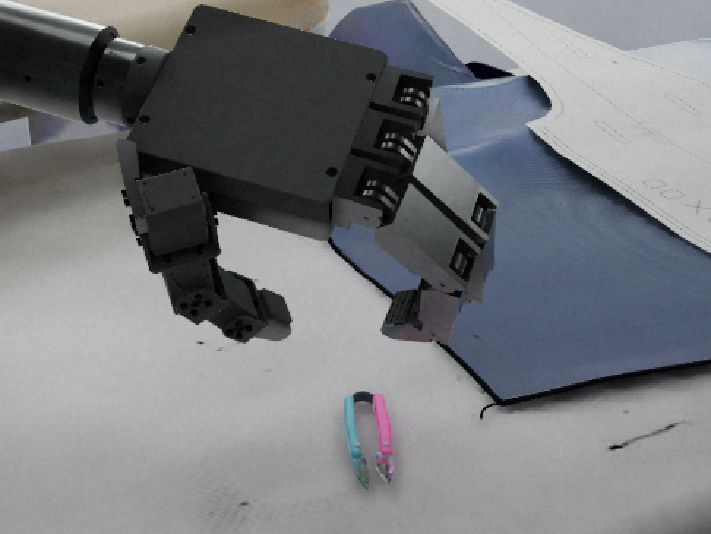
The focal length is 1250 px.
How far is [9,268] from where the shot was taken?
911mm

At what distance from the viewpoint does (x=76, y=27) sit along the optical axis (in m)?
0.613

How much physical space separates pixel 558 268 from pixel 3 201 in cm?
45.7

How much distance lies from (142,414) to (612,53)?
2.465ft

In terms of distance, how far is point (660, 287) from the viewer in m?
0.883

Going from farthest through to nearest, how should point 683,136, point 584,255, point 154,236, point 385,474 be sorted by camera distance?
point 683,136 > point 584,255 > point 385,474 > point 154,236

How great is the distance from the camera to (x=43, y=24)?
0.613 metres

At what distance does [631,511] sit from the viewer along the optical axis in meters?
0.642

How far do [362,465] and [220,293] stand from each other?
125 millimetres

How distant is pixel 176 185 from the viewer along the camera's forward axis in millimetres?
566

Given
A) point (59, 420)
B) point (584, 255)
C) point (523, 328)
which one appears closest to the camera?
point (59, 420)

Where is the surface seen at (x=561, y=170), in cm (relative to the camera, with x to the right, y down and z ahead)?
(17.6, -8.3, 108.3)

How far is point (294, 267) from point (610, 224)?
25.7 centimetres

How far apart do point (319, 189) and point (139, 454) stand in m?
0.205

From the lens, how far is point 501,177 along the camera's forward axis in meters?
1.060

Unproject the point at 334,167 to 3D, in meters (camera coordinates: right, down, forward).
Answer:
(-0.010, -0.046, 0.582)

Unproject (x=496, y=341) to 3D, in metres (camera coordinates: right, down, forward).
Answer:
(0.091, 0.048, 0.806)

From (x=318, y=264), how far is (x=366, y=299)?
0.225 feet

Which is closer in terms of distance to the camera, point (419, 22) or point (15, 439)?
point (15, 439)

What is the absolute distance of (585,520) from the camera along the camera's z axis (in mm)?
635

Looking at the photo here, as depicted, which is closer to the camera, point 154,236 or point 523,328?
point 154,236

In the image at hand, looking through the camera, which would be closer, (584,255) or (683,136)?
(584,255)

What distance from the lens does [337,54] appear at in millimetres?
616
